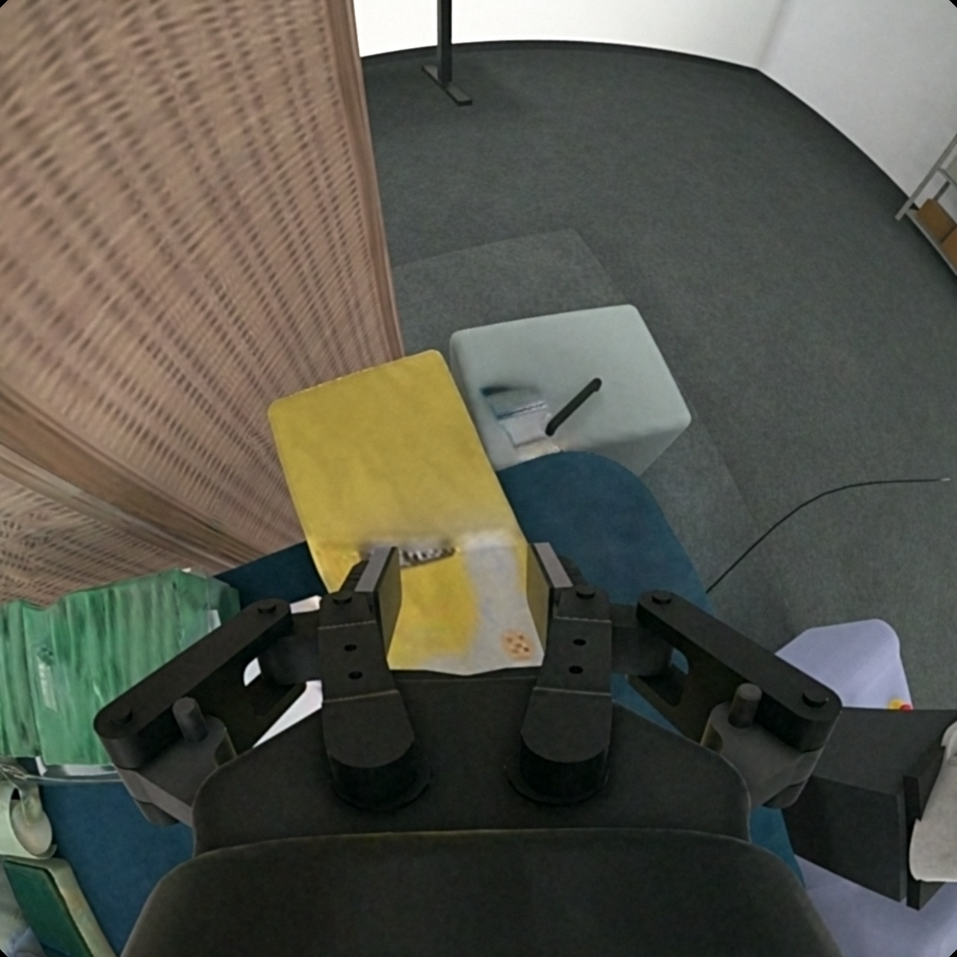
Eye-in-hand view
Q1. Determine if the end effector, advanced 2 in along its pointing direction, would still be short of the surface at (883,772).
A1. no

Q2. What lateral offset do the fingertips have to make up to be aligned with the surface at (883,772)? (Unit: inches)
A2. Just about 14.6 in to the right.

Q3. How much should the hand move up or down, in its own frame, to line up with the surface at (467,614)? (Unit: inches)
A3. Go 1.5 in down.

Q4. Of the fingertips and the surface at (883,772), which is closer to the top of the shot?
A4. The fingertips are nearer the top of the shot than the surface at (883,772).

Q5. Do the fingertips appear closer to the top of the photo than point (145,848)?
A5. Yes.

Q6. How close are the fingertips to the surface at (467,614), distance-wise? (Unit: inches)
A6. Close to 2.3 in.

